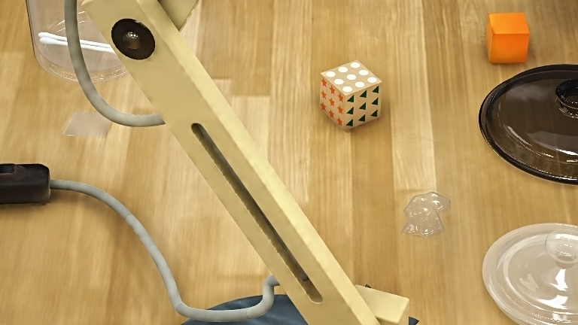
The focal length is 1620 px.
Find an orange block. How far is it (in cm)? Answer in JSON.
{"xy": [507, 31], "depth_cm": 111.6}
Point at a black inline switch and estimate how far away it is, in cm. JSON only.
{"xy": [24, 190], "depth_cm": 99.6}
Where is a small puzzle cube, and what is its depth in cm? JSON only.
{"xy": [341, 98], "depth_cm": 105.5}
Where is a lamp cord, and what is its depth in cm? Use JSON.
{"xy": [190, 314], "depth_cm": 86.3}
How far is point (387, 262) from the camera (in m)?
0.969
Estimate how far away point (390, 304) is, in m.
0.813
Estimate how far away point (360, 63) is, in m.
1.077
